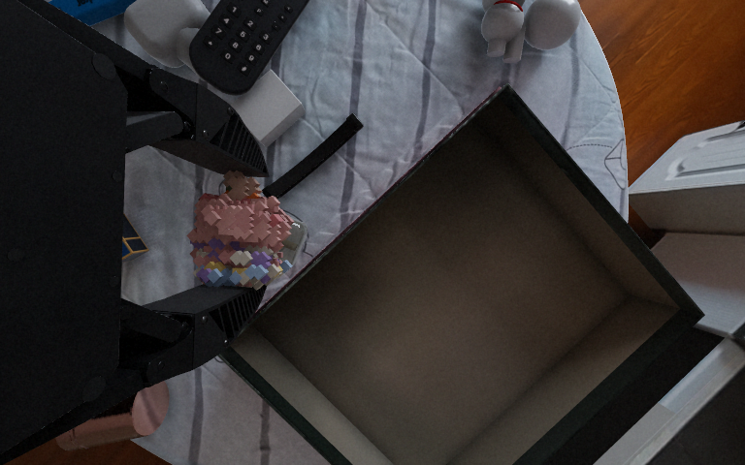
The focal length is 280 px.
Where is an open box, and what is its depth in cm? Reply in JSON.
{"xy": [489, 277], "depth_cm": 26.8}
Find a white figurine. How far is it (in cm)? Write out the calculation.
Position in the image: (542, 35)
Edge pixels: (481, 31), (575, 31)
Span in the image = 575 − 481 = 94 px
Actual span ≈ 7.4 cm
Depth = focal length × actual span ÷ span in the image = 280 × 7.4 ÷ 94 = 22.0 cm
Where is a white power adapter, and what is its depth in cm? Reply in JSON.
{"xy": [268, 119], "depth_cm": 23.1}
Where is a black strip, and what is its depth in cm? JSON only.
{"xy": [337, 140], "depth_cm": 24.4}
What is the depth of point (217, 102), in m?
0.121
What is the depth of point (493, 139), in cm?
26.0
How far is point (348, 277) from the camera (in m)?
0.260
